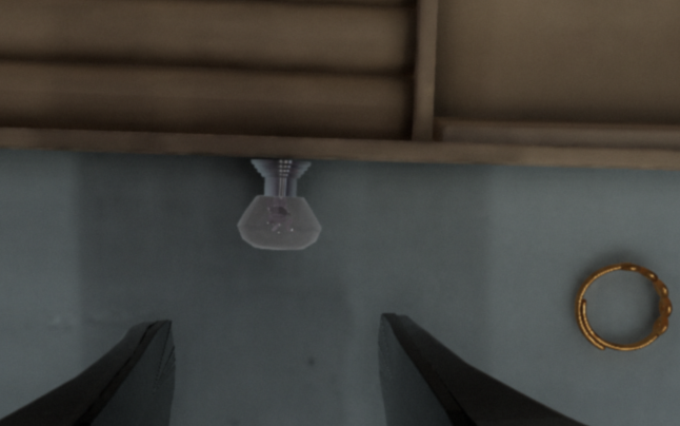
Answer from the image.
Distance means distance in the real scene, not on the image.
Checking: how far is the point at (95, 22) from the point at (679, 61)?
13.3 centimetres
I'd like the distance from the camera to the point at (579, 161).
14.7 centimetres
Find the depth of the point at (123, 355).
11.5 centimetres
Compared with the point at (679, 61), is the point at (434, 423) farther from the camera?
no
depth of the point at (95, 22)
15.4 centimetres
